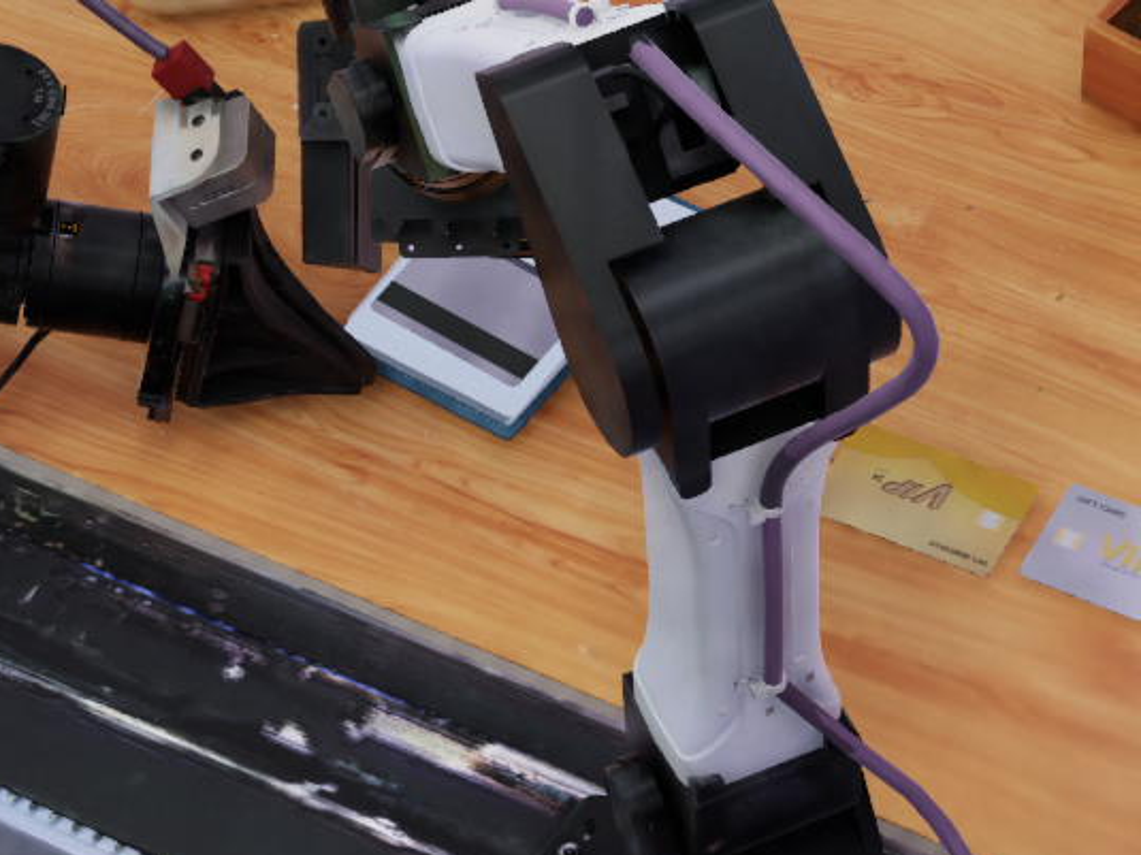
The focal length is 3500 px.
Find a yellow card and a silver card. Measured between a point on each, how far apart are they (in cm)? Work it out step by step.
Yellow card: pixel (879, 468), depth ~ 150.9 cm
Silver card: pixel (1067, 553), depth ~ 146.9 cm
Offset in the image plane ~ 8.2 cm
Depth offset = 150.9 - 146.9 = 4.0 cm
Distance = sqrt(offset in the image plane**2 + depth offset**2) = sqrt(8.2**2 + 4.0**2) = 9.1 cm
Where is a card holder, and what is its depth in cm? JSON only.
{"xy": [463, 401], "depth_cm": 155.7}
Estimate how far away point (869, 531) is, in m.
1.490
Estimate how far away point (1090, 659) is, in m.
1.438
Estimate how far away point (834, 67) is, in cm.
165.6
